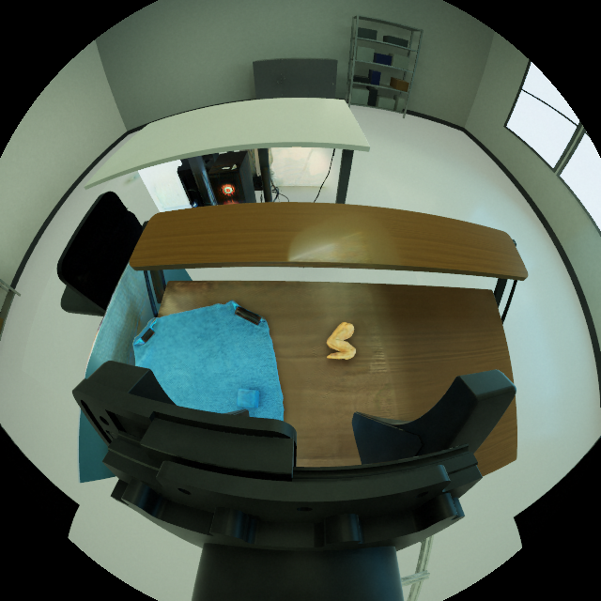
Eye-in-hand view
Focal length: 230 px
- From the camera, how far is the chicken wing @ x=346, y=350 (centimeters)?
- about 37 centimeters
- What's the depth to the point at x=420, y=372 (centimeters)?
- about 36 centimeters
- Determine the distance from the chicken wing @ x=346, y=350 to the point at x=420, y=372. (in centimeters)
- about 15 centimeters
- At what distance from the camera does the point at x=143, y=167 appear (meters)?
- about 0.77 meters
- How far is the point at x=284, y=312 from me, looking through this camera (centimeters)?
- about 42 centimeters
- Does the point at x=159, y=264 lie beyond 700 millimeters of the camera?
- no
